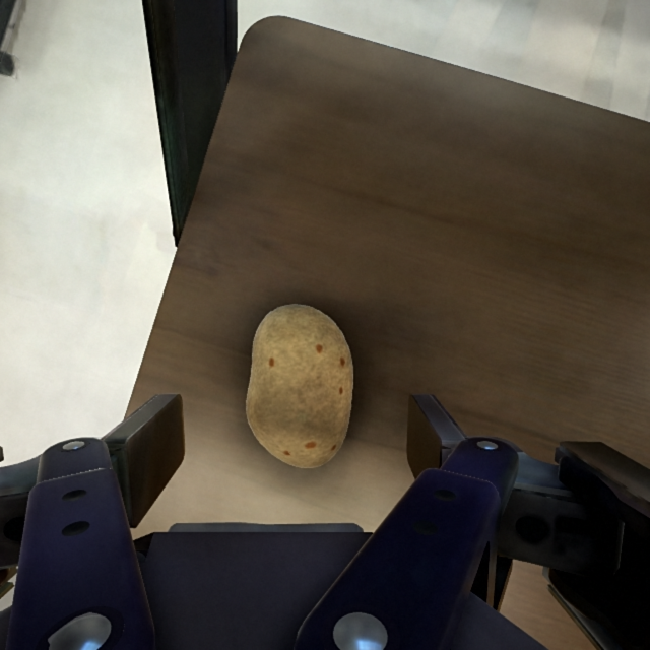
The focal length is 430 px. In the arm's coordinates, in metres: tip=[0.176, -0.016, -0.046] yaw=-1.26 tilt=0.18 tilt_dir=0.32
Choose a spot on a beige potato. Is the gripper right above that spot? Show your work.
Beige potato: at (317, 382)
Where the gripper would land: (297, 414)
Error right in the image ≈ 0.006 m
Error up in the image ≈ 0.011 m
Image right, in the arm's axes = (cos(yaw), sin(yaw)) = (cos(-1.26), sin(-1.26)) = (0.306, -0.952)
Image up, in the arm's axes = (-sin(yaw), cos(yaw)) = (0.952, 0.306)
Move = error right × image right + error up × image up = 0.006 × (0.306, -0.952) + 0.011 × (0.952, 0.306) = (0.012, -0.002) m
Goal = tip + move = (0.176, -0.016) + (0.012, -0.002) = (0.188, -0.018) m
Distance to move = √(0.012² + (-0.002)²) = 0.012 m
Lined up (within 0.02 m)? 0.012 < 0.02, so yes
